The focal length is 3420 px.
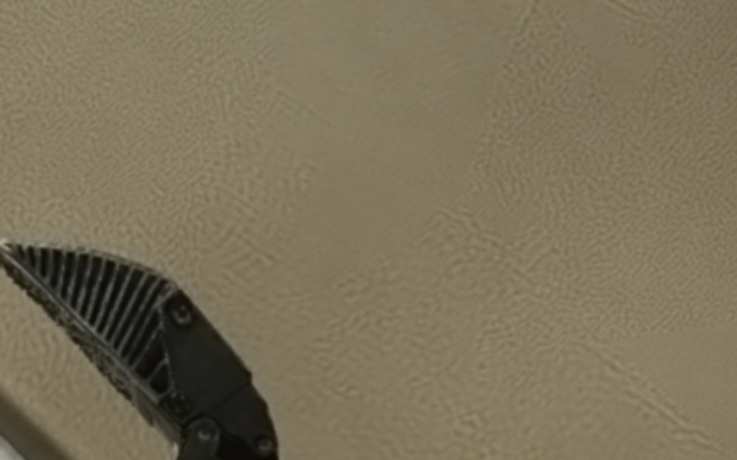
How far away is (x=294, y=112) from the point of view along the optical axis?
1.155 meters

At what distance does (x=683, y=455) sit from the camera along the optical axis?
1118 millimetres

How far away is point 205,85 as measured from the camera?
1156 mm

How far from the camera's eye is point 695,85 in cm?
116.7

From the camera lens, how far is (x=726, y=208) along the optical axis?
3.775 ft

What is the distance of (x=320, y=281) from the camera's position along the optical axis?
113.4 centimetres

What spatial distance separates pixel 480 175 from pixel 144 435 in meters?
0.145

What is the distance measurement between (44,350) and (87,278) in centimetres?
21.5

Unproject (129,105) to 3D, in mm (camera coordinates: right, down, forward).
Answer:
(-81, -42, 1152)

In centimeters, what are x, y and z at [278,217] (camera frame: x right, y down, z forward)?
(-3.0, -0.4, 114.1)

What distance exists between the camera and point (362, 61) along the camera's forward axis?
45.78 inches

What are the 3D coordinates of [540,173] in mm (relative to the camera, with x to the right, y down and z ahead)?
(58, -19, 1152)

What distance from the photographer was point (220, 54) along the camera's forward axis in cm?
116.1

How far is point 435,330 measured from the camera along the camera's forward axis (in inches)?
44.49
